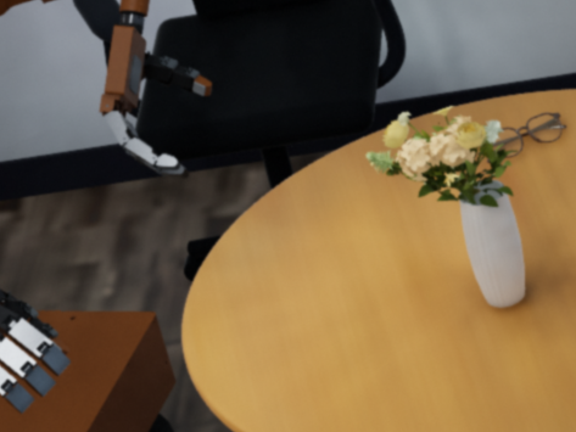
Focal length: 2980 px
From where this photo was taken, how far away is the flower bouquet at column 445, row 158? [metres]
4.28 m
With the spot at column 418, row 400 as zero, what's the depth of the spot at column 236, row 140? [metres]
1.33 m
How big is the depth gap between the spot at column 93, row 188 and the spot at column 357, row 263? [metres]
1.87 m
